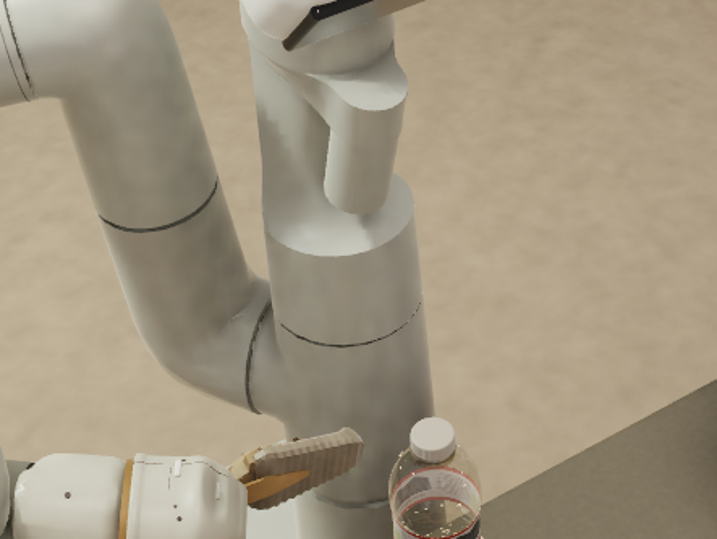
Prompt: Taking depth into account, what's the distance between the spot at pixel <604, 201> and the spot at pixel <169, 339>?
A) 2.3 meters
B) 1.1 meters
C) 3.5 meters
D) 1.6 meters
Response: D) 1.6 meters

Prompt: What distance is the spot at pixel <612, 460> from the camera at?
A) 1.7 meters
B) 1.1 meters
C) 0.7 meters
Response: B) 1.1 meters

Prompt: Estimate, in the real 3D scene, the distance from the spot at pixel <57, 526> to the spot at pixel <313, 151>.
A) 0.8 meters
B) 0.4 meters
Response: B) 0.4 meters

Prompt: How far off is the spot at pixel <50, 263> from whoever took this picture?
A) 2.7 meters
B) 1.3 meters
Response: A) 2.7 meters

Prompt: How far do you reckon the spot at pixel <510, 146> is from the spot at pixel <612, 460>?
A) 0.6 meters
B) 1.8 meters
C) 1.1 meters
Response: B) 1.8 meters

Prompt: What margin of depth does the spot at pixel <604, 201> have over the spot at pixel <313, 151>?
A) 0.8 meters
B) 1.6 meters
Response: B) 1.6 meters

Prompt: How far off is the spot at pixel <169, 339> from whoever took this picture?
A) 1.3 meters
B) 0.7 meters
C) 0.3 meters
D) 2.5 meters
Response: A) 1.3 meters

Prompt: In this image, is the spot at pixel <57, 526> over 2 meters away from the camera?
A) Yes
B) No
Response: B) No

